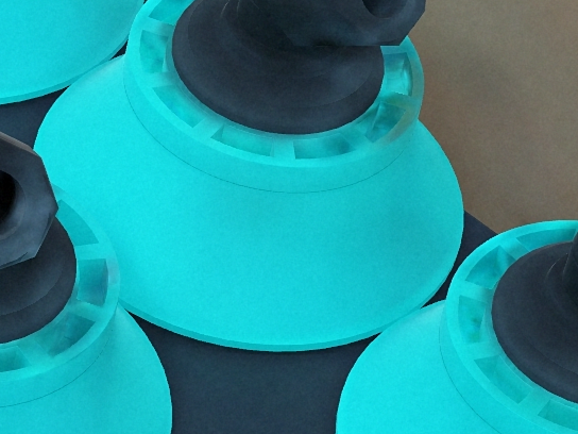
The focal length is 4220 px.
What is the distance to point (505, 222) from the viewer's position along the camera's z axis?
633mm

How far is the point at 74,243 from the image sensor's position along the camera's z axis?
1.853ft

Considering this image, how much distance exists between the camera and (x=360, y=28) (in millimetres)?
564

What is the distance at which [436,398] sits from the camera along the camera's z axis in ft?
1.841

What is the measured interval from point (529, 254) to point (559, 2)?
0.176 ft

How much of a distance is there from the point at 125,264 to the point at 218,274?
13 millimetres

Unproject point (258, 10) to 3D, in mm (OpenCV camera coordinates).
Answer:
(-4, -28, 577)

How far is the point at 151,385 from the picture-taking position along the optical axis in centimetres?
57.0

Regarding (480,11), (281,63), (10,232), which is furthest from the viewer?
(480,11)

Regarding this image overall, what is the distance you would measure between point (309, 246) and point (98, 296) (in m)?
0.038

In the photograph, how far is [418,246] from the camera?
0.596 meters

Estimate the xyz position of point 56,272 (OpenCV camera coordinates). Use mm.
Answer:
(-30, 7, 547)

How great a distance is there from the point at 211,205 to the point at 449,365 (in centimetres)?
4.5

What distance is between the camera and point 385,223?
59.0cm

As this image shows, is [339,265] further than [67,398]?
Yes

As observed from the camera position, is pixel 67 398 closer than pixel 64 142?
Yes

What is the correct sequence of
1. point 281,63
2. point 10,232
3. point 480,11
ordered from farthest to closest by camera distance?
point 480,11 > point 281,63 > point 10,232

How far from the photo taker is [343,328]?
588 millimetres

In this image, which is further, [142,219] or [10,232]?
[142,219]

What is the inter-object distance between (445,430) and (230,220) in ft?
0.149

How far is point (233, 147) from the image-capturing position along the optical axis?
58.1cm

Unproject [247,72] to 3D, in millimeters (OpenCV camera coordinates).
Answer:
(-6, -20, 580)

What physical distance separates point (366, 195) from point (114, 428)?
5.4 cm
